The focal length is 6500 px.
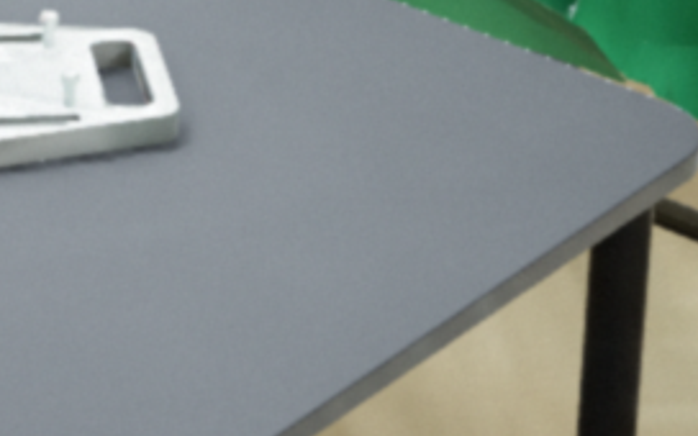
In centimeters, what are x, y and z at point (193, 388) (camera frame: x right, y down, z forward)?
(-9.1, 10.0, 383.0)

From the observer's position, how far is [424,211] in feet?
13.220

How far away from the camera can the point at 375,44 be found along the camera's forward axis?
166.06 inches

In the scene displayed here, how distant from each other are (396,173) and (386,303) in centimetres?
16.3

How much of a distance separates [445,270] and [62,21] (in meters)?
0.389

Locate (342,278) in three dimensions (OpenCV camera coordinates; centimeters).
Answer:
(-0.4, 3.7, 395.2)

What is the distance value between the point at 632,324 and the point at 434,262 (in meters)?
0.229

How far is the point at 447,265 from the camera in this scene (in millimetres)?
3973

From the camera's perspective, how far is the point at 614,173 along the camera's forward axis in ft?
13.401

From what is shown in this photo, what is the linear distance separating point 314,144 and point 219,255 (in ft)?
0.511

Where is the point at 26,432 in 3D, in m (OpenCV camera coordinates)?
(-0.187, 0.124, 3.778)

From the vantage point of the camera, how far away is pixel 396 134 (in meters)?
4.114

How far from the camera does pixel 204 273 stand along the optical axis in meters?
3.949

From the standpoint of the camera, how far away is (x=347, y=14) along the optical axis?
425.3cm

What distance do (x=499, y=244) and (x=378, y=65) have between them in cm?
23.8

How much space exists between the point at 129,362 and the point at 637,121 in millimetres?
454

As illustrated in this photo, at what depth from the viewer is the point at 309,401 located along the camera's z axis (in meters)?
3.824

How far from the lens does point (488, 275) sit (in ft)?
13.006
